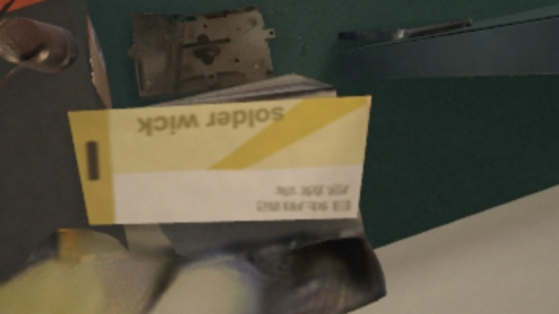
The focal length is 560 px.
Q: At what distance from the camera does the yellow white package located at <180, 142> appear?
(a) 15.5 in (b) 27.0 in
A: a
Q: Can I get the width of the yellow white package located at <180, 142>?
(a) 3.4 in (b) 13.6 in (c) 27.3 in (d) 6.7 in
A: a
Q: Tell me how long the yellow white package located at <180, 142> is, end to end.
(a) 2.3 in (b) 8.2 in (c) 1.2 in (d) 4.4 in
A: b
